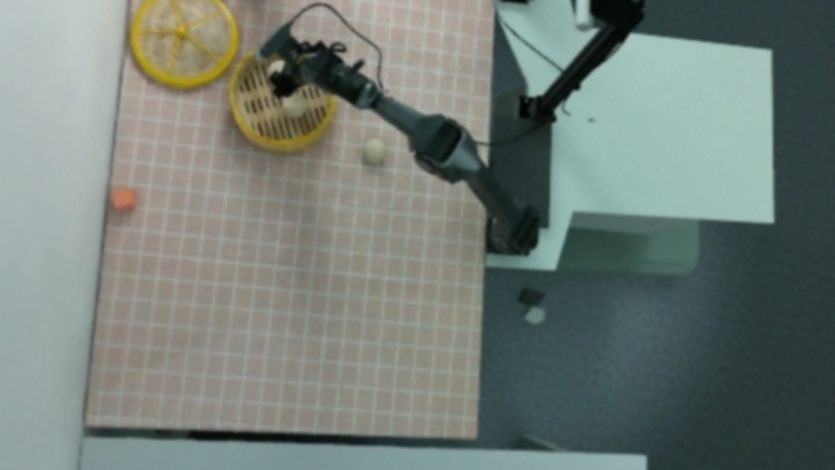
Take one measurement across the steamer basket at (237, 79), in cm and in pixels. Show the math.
Actual span ~ 22.3 cm
Edge pixels: (233, 74), (320, 139)
Span in pixels = sqrt((320 - 233)**2 + (139 - 74)**2) = 109 px
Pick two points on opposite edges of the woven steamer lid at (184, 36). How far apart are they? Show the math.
Actual span ~ 22.0 cm
Edge pixels: (131, 36), (238, 36)
Span in pixels = 238 - 131 = 107 px
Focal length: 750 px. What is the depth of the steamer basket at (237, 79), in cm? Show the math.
Depth = focal length * actual span / span in pixels = 750 * 22.3 / 109 = 153.4 cm
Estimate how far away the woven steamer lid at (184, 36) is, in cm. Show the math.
Depth = focal length * actual span / span in pixels = 750 * 22.0 / 107 = 154.2 cm
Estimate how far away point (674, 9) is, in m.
2.642
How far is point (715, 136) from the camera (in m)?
1.801
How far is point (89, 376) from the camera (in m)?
1.539
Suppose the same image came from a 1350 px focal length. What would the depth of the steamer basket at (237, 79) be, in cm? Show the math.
Depth = focal length * actual span / span in pixels = 1350 * 22.3 / 109 = 276.2 cm
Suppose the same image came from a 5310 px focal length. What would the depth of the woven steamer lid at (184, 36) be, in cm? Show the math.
Depth = focal length * actual span / span in pixels = 5310 * 22.0 / 107 = 1091.8 cm
